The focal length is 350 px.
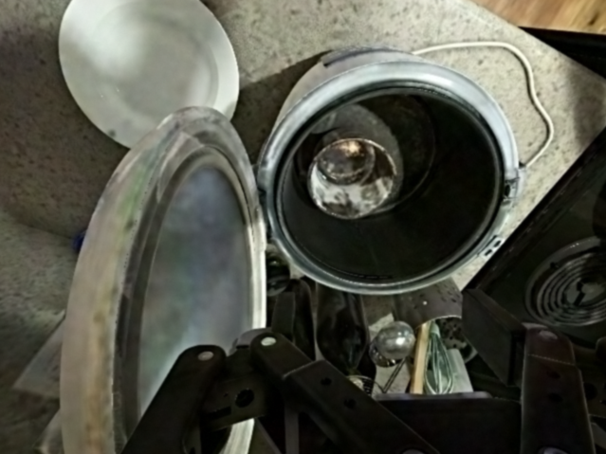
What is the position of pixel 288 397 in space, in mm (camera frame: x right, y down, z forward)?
(-3, 42, 91)

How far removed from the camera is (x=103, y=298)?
120 mm

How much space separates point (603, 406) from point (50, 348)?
0.583 metres

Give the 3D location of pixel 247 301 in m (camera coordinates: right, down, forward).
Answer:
(-0.053, 0.069, 0.341)

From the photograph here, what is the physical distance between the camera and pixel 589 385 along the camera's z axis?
0.349ft

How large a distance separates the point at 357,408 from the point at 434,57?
51.8 cm

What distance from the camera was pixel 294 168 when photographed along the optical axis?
47.6 cm

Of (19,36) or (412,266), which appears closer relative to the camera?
(412,266)

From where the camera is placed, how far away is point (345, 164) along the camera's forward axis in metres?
0.479

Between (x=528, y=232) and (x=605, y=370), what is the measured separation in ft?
2.000

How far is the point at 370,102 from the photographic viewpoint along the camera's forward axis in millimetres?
432

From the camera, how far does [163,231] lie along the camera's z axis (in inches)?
6.97

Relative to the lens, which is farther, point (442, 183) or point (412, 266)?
point (442, 183)

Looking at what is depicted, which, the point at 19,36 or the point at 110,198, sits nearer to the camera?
the point at 110,198

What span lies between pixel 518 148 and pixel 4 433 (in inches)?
30.57

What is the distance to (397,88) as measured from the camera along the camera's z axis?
295mm

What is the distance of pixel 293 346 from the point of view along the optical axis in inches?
4.26
